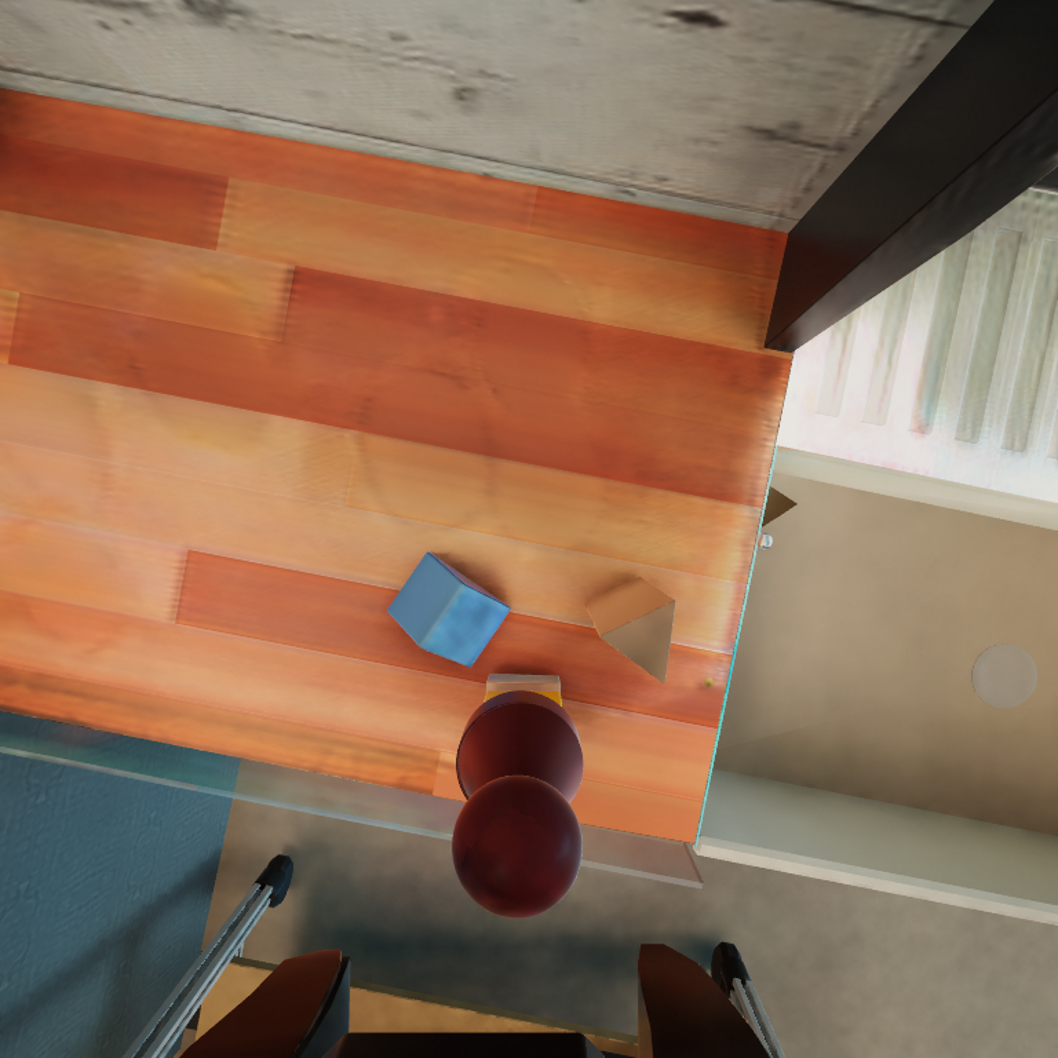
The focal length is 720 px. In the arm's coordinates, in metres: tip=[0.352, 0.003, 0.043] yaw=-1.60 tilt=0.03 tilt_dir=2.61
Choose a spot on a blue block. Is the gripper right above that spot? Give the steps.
Blue block: at (458, 613)
Spot straight below the gripper: (500, 914)
Offset right in the picture ≈ -0.023 m
Offset up in the picture ≈ 0.052 m
Picture right, in the arm's axes = (cos(yaw), sin(yaw)) = (cos(-1.60), sin(-1.60)) = (-0.029, -1.000)
Picture up, in the arm's axes = (-sin(yaw), cos(yaw)) = (1.000, -0.029)
Move = offset right × picture right + offset up × picture up = -0.023 × (-0.029, -1.000) + 0.052 × (1.000, -0.029) = (0.053, 0.021) m
Goal = tip + move = (0.352, 0.003) + (0.053, 0.021) = (0.405, 0.024) m
Length of the move = √(0.053² + 0.021²) = 0.057 m
Lined up (within 0.02 m)? 0.057 ≥ 0.02, so no
